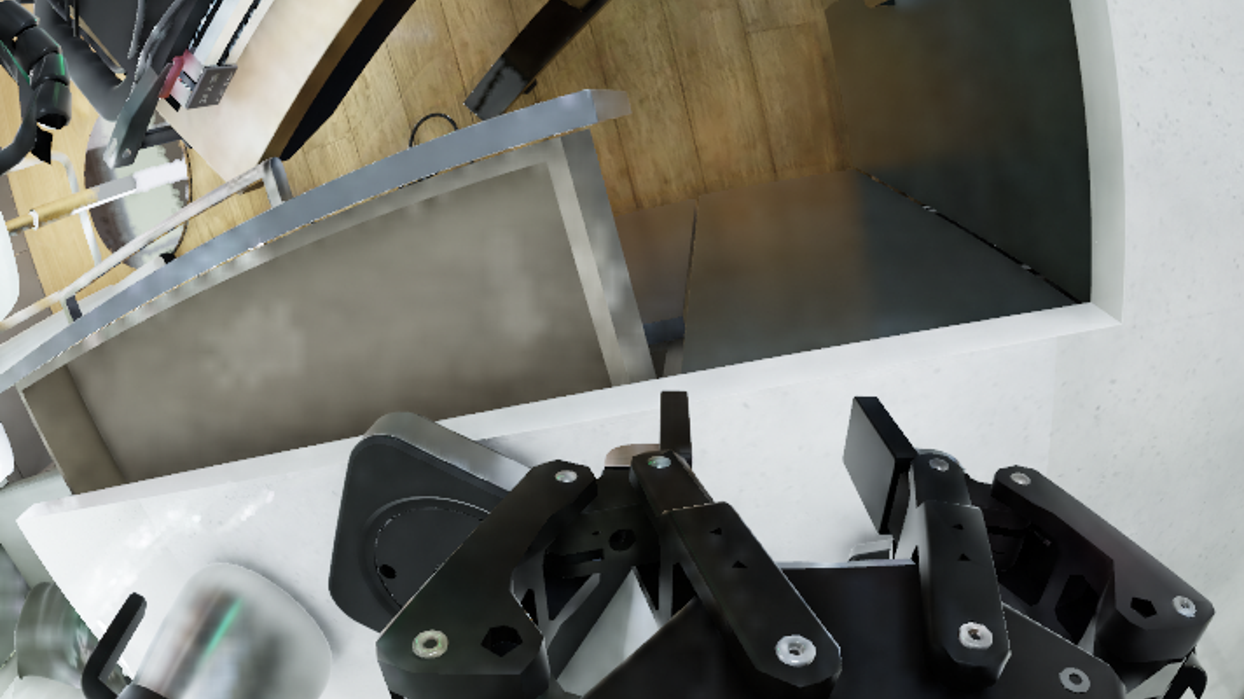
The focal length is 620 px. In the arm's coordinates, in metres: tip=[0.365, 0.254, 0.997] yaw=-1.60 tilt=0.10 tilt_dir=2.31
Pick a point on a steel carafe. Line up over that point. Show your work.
Steel carafe: pixel (250, 685)
Spot straight below the gripper: (717, 143)
Offset right in the picture ≈ -0.331 m
Offset up in the picture ≈ -0.280 m
Picture right, in the arm's axes = (cos(yaw), sin(yaw)) = (cos(-1.60), sin(-1.60)) = (-0.029, -1.000)
Picture up, in the arm's axes = (-sin(yaw), cos(yaw)) = (1.000, -0.029)
Move = offset right * picture right + offset up * picture up = -0.331 * (-0.029, -1.000) + (-0.280) * (1.000, -0.029) = (-0.270, 0.339) m
Target = tip + move = (0.365, 0.254) + (-0.270, 0.339) = (0.095, 0.593) m
Length of the move = sqrt((-0.270)^2 + 0.339^2) = 0.433 m
Lined up to begin with (within 0.02 m)? 0.433 >= 0.02, so no
